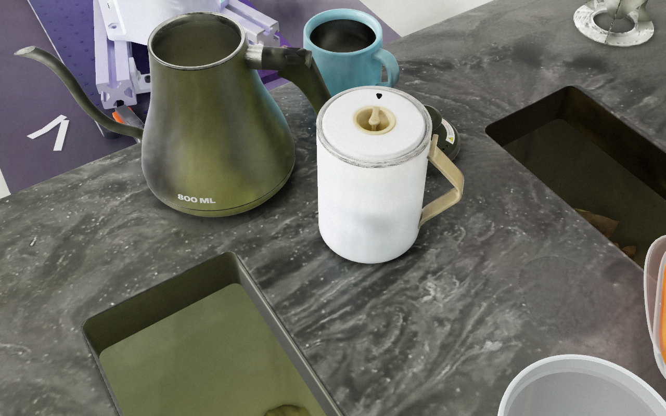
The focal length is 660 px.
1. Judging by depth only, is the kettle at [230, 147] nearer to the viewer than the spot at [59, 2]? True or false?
true
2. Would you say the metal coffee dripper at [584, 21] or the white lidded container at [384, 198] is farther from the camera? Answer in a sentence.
The metal coffee dripper sits farther back.
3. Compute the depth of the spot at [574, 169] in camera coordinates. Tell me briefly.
Somewhere near 92.6 cm.
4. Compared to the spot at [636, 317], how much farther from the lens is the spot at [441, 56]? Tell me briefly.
23.4 cm, approximately.
